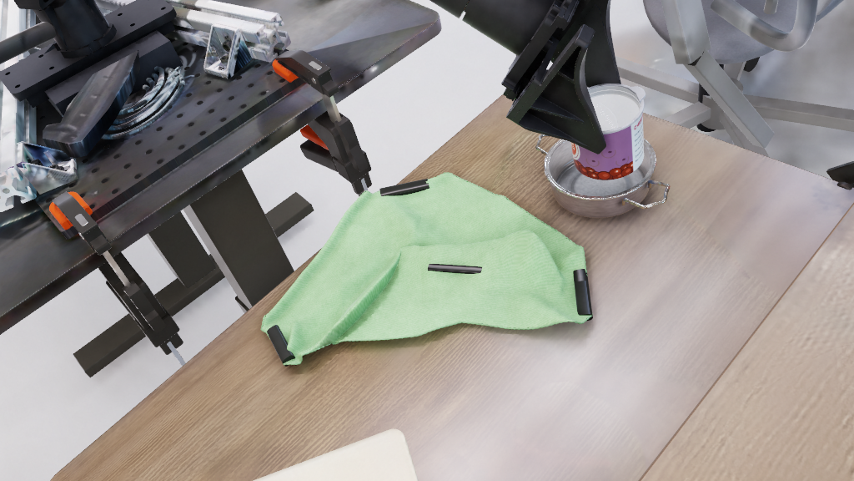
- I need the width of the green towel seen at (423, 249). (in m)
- Around 0.253 metres, I'd say.
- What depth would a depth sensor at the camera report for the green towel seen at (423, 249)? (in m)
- Depth: 0.675 metres.
